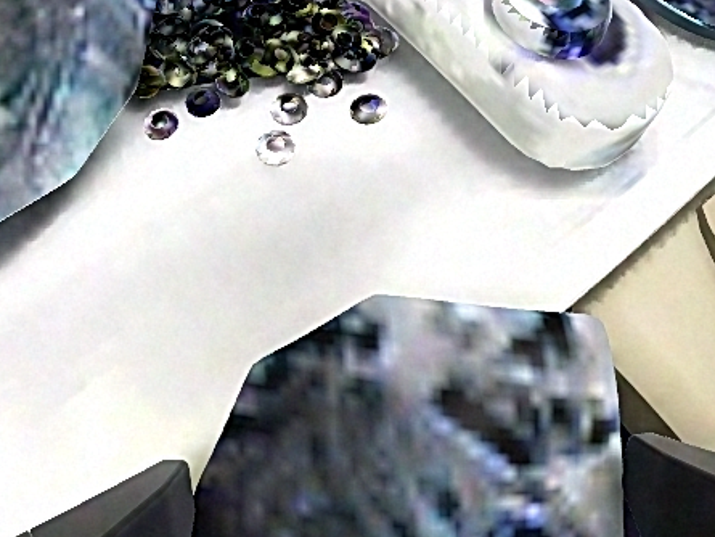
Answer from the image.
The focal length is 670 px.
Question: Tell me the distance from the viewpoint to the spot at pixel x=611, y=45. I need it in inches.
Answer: About 5.9 in

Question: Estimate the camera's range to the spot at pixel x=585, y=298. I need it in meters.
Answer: About 0.384 m

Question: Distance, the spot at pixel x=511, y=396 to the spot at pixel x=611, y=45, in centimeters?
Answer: About 9.2 cm

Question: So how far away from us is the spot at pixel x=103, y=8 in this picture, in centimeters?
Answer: About 13.8 cm

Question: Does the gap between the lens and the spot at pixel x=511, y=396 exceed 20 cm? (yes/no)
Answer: No

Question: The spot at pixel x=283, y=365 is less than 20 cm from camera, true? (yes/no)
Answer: Yes

